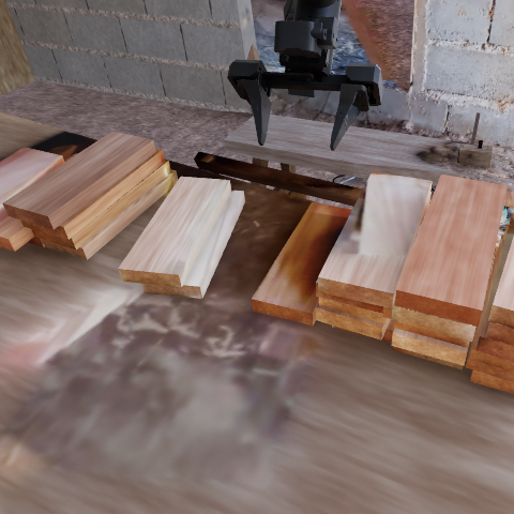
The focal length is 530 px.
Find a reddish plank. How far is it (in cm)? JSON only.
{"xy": [442, 262], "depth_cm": 48.2}
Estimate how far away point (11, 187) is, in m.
0.700
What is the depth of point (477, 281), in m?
0.463
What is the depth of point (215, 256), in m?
0.655
